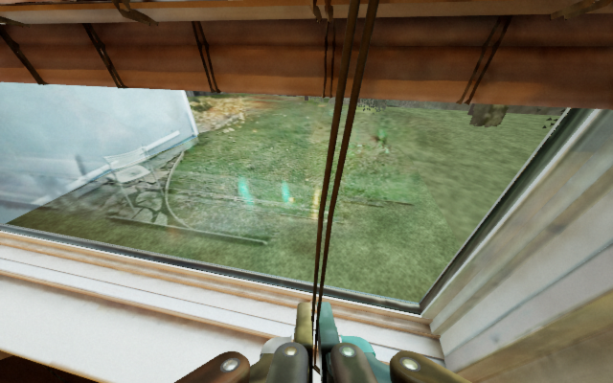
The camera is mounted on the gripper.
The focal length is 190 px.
For this image, determine the depth of the blind cord at x=355, y=94. [centimeters] Leave out the unit.
3.3
For this image, determine the depth of pixel x=401, y=332. [centimeters] Leave out the unit.
29.4
Given 8.3 cm, is pixel x=543, y=315 nearer the camera than that?
nope
Which one is closer up, pixel x=307, y=300 or pixel x=385, y=29?
pixel x=385, y=29
Pixel x=433, y=314 is less than 70 cm from camera, true?
yep
Say which is more distant from the camera: pixel x=50, y=53 or pixel x=251, y=310.
pixel x=251, y=310
